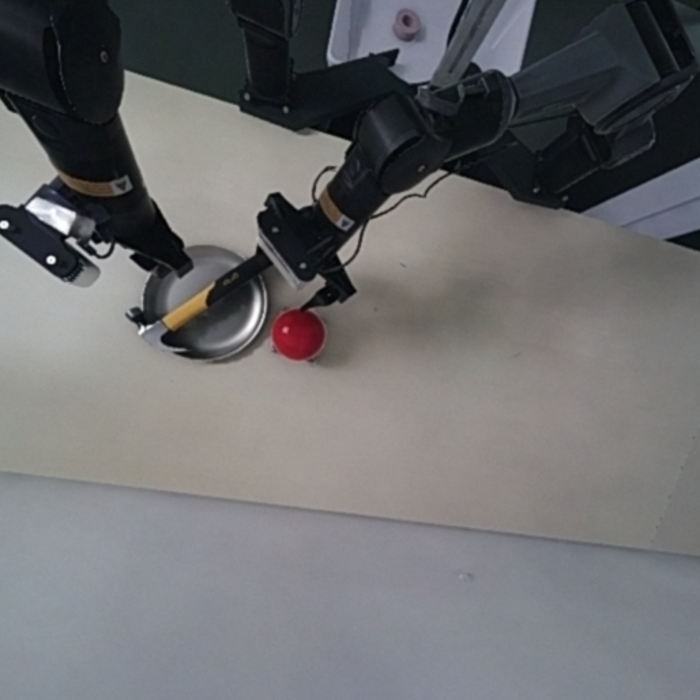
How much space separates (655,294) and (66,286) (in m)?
1.209

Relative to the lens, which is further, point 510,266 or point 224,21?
point 224,21

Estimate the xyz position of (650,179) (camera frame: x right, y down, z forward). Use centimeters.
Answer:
(120.8, -71.9, 118.9)

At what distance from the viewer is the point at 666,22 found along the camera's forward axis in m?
0.268

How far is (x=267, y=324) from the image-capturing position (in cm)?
48.4

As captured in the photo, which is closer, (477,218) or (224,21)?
(477,218)

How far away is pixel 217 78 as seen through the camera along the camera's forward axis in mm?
1125

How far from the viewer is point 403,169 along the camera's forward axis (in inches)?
9.04

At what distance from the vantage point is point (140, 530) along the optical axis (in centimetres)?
35.4

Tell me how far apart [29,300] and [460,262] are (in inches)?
30.32

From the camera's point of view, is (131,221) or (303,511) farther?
(303,511)

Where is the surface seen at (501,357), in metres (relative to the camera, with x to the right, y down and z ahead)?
(0.302, 0.005, 0.604)

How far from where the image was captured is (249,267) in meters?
0.440

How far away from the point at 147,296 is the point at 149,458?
0.265 meters

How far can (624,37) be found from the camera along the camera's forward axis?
24.2cm

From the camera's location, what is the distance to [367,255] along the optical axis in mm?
530

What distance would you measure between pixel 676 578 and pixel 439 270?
0.690 metres
